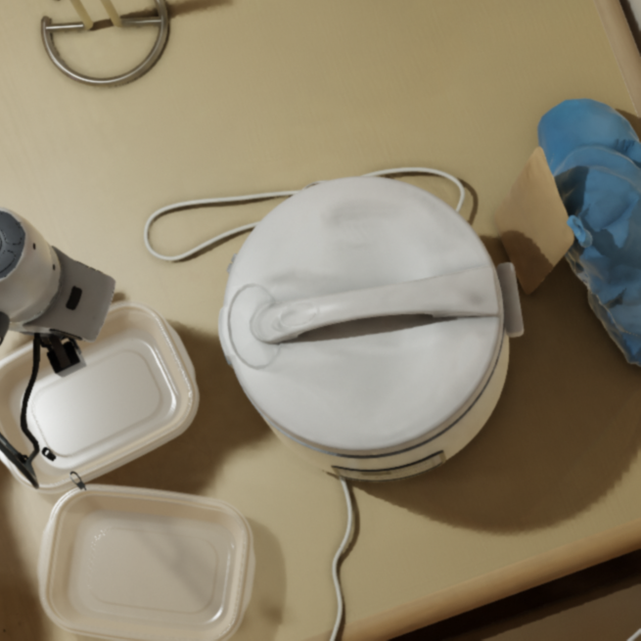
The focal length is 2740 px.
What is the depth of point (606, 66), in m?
2.82
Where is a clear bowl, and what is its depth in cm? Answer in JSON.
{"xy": [111, 539], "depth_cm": 276.3}
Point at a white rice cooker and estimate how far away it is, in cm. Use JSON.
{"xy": [386, 388], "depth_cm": 254.1}
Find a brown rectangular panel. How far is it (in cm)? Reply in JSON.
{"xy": [530, 225], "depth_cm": 268.0}
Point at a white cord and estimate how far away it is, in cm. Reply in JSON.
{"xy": [261, 196], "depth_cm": 282.2}
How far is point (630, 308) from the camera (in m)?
2.67
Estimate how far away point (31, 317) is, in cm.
249.5
